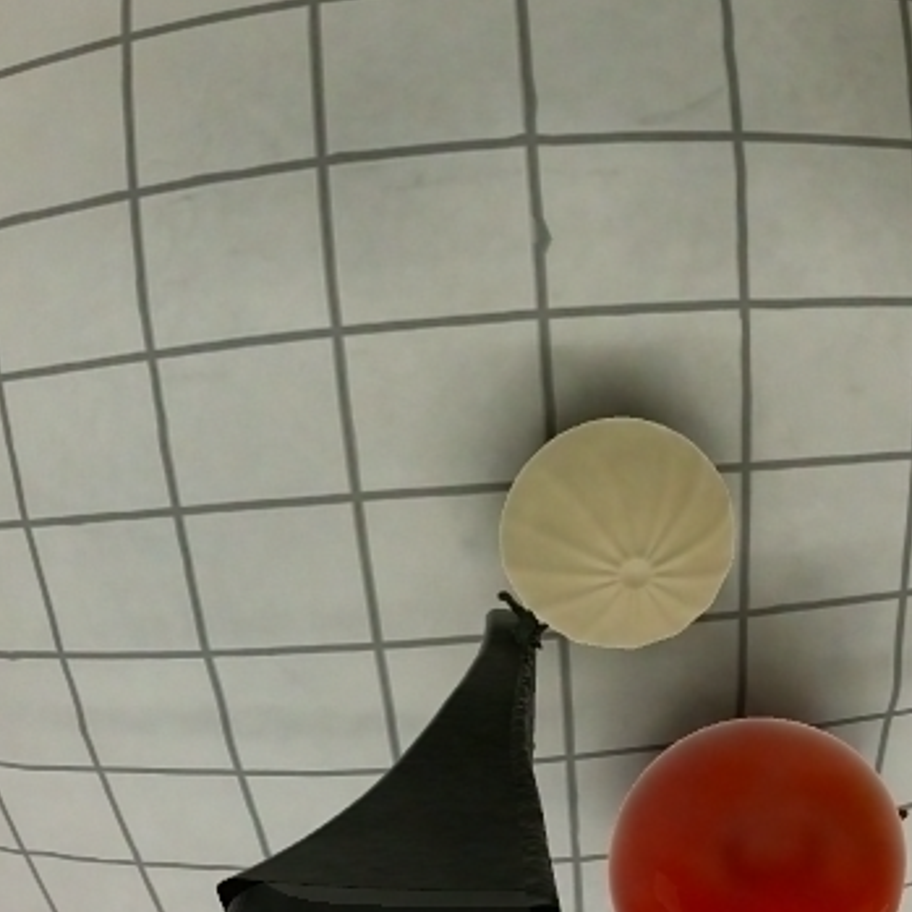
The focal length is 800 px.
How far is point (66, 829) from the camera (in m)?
0.215
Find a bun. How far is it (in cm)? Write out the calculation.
Pixel: (665, 537)
Edges: (499, 533), (734, 533)
Span in the image = 734 - 499 = 235 px
Actual span ~ 5.0 cm
Depth = focal length * actual span / span in the image = 800 * 5.0 / 235 = 17.0 cm
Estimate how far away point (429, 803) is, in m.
0.063
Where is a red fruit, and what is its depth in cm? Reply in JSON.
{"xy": [722, 824], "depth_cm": 16.0}
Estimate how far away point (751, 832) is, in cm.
15.6
